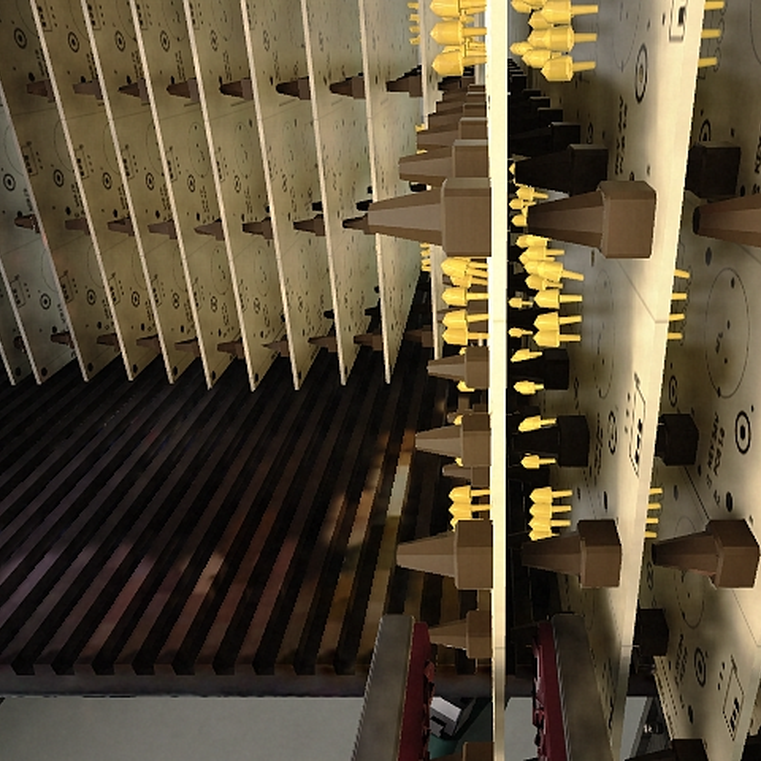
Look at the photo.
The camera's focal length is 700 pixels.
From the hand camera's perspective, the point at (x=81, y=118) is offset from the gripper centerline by 61 millimetres up.
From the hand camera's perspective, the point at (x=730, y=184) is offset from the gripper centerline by 71 millimetres up.
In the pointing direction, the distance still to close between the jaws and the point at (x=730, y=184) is 32 millimetres.
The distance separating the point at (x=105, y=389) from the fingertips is 258 millimetres.
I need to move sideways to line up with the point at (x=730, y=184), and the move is 40 millimetres to the right.
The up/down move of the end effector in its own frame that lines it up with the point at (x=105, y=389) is 49 millimetres down.
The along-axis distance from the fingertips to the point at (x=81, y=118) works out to 212 millimetres.
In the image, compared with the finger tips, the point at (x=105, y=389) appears higher.
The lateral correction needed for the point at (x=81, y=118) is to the left.
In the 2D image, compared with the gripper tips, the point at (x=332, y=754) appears lower.
